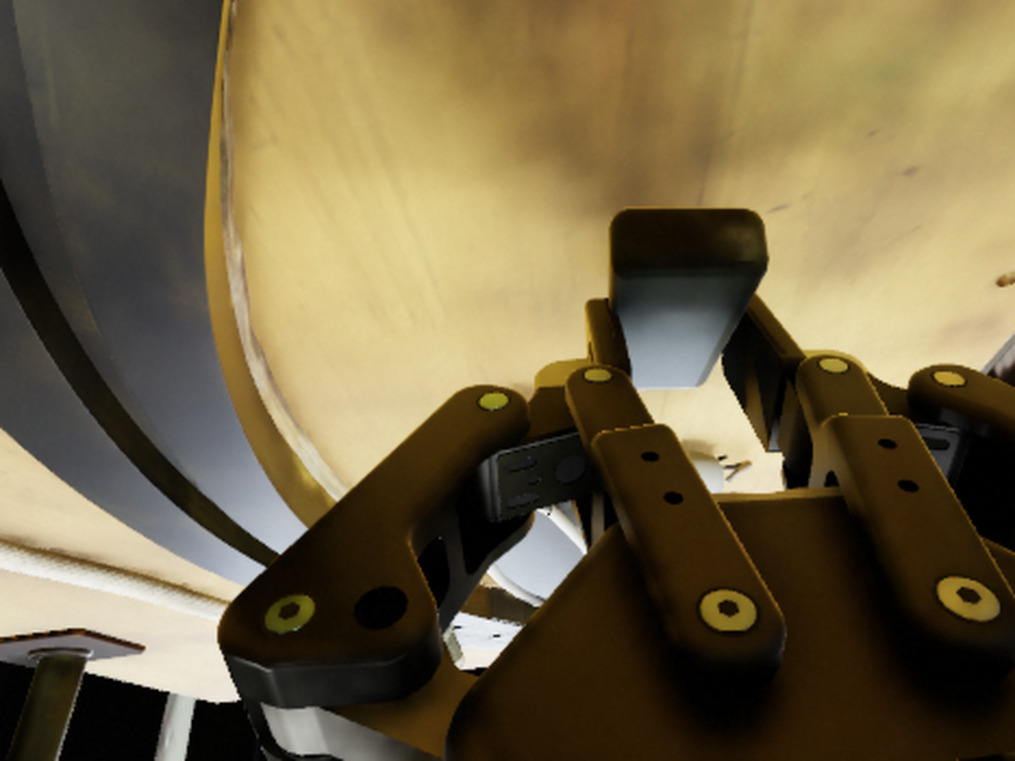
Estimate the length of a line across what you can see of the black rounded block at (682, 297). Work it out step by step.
Actual span ≈ 3.0 cm
Edges: (609, 297), (752, 297)
Span in pixels = 752 - 609 = 143 px
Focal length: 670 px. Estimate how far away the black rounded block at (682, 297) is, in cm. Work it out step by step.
Depth = focal length * actual span / span in pixels = 670 * 3.0 / 143 = 14.1 cm
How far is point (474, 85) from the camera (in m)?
0.151
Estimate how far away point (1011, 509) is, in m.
0.118
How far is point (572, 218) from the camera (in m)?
0.190
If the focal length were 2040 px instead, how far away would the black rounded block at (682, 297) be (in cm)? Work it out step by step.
Depth = focal length * actual span / span in pixels = 2040 * 3.0 / 143 = 42.8 cm
